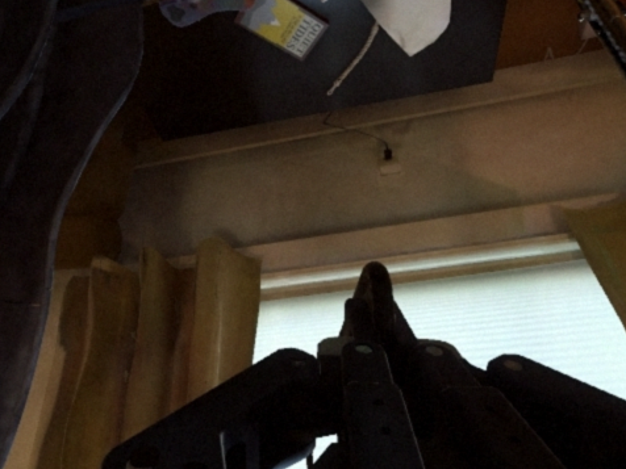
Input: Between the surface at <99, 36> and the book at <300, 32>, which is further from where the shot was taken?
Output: The book at <300, 32>
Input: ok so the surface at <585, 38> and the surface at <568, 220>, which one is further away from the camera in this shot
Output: The surface at <585, 38>
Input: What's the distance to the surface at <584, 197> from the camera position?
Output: About 53.8 in
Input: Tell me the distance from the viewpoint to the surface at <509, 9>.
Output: About 60.6 in
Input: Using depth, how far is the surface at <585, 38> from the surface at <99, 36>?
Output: About 62.9 in
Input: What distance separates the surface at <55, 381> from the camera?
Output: About 46.3 in
